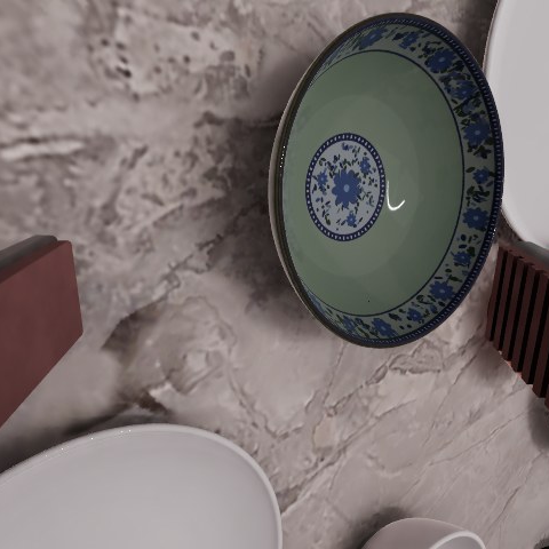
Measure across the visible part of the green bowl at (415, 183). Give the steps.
Real span ≈ 15.2 cm
Opposite edges: (386, 12), (386, 348)
Apparent span = 348 - 12 = 336 px
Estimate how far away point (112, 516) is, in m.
0.22
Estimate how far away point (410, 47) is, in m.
0.23
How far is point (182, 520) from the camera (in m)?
0.24
